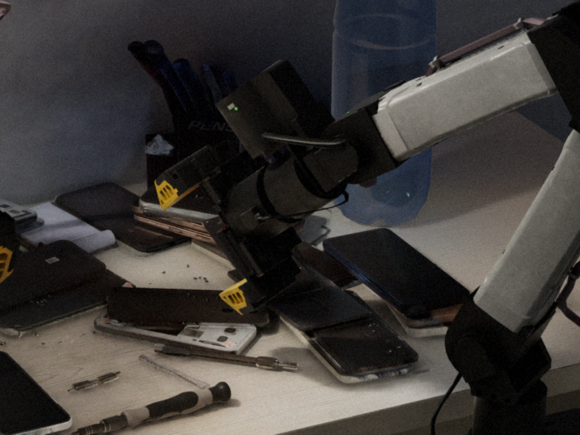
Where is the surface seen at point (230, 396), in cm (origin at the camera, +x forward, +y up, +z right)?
(279.8, -16.0, -5.3)

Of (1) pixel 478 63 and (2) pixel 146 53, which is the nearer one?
(1) pixel 478 63

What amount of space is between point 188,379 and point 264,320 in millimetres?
131

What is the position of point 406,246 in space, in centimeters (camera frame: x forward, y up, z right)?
(305.5, -2.8, 11.3)

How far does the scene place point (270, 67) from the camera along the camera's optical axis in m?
2.694

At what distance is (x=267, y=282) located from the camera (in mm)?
2787

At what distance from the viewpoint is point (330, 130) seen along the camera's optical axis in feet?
8.710

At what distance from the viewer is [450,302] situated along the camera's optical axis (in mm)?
2956

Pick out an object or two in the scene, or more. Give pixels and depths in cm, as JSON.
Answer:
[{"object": "black phone", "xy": [21, 412], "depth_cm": 276.0}, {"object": "dark phone back cover", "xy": [178, 306], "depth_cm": 296.0}]

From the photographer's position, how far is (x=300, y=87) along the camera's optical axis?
2704mm

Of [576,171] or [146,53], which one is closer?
[576,171]

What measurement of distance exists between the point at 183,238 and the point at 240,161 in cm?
31.4

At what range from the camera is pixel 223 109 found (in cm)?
270.8

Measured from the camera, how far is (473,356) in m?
2.654

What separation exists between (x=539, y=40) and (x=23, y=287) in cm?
67.5

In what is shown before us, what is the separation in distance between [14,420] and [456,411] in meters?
0.405

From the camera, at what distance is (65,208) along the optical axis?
124.29 inches

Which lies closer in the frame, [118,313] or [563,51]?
[563,51]
